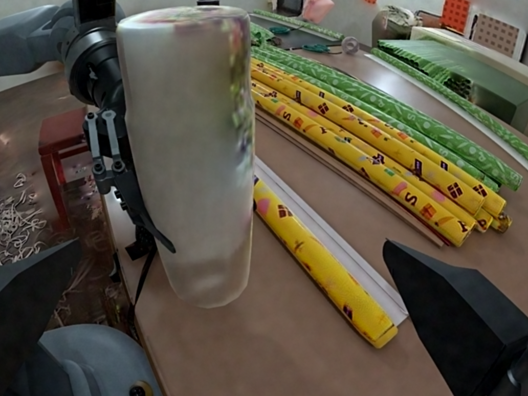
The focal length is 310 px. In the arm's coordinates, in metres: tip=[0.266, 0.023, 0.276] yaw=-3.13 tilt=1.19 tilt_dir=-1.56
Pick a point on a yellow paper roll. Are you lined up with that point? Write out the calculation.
Yellow paper roll: pixel (350, 298)
Spot straight below the gripper: (235, 373)
Offset right in the image ≈ 0.105 m
Offset up in the image ≈ 0.058 m
Image right, in the arm's axes = (cos(yaw), sin(yaw)) = (cos(-3.13), sin(-3.13)) = (-1.000, -0.012)
Image up, in the arm's axes = (-sin(yaw), cos(yaw)) = (0.012, -1.000)
Move = offset right × image right + offset up × image up = 0.105 × (-1.000, -0.012) + 0.058 × (0.012, -1.000) = (-0.104, -0.059) m
Goal = tip + move = (0.266, 0.023) + (-0.104, -0.059) = (0.162, -0.036) m
Distance to move = √((-0.104)² + (-0.059)²) = 0.120 m
Lined up (within 0.02 m)? 0.120 ≥ 0.02, so no
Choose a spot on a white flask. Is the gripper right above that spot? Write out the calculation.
White flask: pixel (211, 99)
Spot straight below the gripper: (235, 373)
Offset right in the image ≈ -0.008 m
Offset up in the image ≈ 0.043 m
Image right, in the arm's axes = (cos(yaw), sin(yaw)) = (cos(-3.13), sin(-3.13)) = (-1.000, -0.012)
Image up, in the arm's axes = (-sin(yaw), cos(yaw)) = (0.012, -1.000)
Move = offset right × image right + offset up × image up = -0.008 × (-1.000, -0.012) + 0.043 × (0.012, -1.000) = (0.009, -0.043) m
Goal = tip + move = (0.266, 0.023) + (0.009, -0.043) = (0.275, -0.020) m
Distance to move = √(0.009² + (-0.043)²) = 0.044 m
Lined up (within 0.02 m)? 0.044 ≥ 0.02, so no
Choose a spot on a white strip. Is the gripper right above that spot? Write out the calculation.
White strip: pixel (363, 265)
Spot straight below the gripper: (235, 373)
Offset right in the image ≈ 0.138 m
Offset up in the image ≈ 0.107 m
Image right, in the arm's axes = (cos(yaw), sin(yaw)) = (cos(-3.13), sin(-3.13)) = (-1.000, -0.012)
Image up, in the arm's axes = (-sin(yaw), cos(yaw)) = (0.012, -1.000)
Move = offset right × image right + offset up × image up = 0.138 × (-1.000, -0.012) + 0.107 × (0.012, -1.000) = (-0.137, -0.109) m
Goal = tip + move = (0.266, 0.023) + (-0.137, -0.109) = (0.129, -0.086) m
Distance to move = √((-0.137)² + (-0.109)²) = 0.175 m
Lined up (within 0.02 m)? 0.175 ≥ 0.02, so no
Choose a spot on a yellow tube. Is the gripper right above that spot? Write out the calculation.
Yellow tube: pixel (440, 176)
Spot straight below the gripper: (235, 373)
Offset right in the image ≈ 0.278 m
Offset up in the image ≈ 0.207 m
Image right, in the arm's axes = (cos(yaw), sin(yaw)) = (cos(-3.13), sin(-3.13)) = (-1.000, -0.012)
Image up, in the arm's axes = (-sin(yaw), cos(yaw)) = (0.012, -1.000)
Move = offset right × image right + offset up × image up = 0.278 × (-1.000, -0.012) + 0.207 × (0.012, -1.000) = (-0.276, -0.210) m
Goal = tip + move = (0.266, 0.023) + (-0.276, -0.210) = (-0.010, -0.187) m
Distance to move = √((-0.276)² + (-0.210)²) = 0.347 m
Lined up (within 0.02 m)? 0.347 ≥ 0.02, so no
